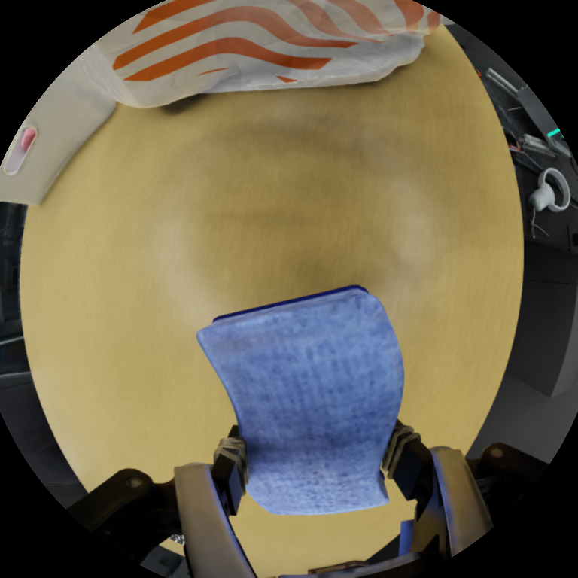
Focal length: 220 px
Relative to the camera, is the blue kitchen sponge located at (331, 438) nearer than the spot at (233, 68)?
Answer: Yes
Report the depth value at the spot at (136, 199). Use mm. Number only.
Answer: 175
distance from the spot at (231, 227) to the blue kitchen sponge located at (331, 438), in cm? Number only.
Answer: 16
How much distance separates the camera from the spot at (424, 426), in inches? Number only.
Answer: 6
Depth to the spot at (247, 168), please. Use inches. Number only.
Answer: 6
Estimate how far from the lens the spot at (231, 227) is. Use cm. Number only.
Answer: 17
